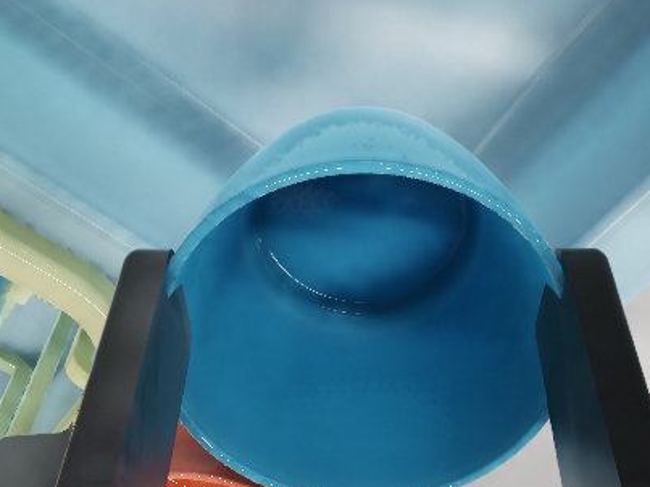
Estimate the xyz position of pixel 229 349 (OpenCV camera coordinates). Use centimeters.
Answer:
(-1.6, 1.7, 13.5)

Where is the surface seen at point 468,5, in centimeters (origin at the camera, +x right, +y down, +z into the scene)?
(3.5, -5.8, 19.8)

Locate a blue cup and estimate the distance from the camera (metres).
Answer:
(355,249), 0.149 metres

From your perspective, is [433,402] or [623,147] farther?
[623,147]

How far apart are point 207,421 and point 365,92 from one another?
113 millimetres

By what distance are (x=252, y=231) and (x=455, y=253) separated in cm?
3.7

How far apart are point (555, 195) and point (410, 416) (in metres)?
0.07

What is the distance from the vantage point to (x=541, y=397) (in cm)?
11.7

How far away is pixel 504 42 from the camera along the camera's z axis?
202 mm

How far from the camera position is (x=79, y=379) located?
0.18m

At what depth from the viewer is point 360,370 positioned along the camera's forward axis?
0.481ft

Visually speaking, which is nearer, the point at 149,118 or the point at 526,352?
the point at 526,352

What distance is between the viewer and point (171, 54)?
207mm

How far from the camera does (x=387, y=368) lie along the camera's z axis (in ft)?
0.48

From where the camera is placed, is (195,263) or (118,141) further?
(118,141)

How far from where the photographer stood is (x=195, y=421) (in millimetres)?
120

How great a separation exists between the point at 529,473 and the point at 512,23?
0.20 metres

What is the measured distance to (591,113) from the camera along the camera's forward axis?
192mm
